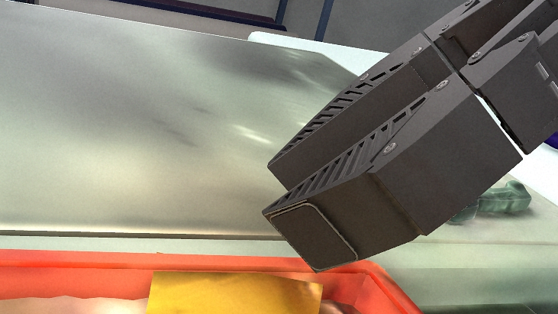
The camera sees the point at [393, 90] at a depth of 25.8 centimetres.
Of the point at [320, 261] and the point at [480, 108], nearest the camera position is the point at [480, 108].
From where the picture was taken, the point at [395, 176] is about 19.6 centimetres away.
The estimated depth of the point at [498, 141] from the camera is 19.6 centimetres.
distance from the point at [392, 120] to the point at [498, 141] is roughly 3.4 centimetres
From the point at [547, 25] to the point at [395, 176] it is 6.5 centimetres.
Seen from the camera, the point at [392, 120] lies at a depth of 21.8 centimetres.
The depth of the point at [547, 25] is 20.9 centimetres.
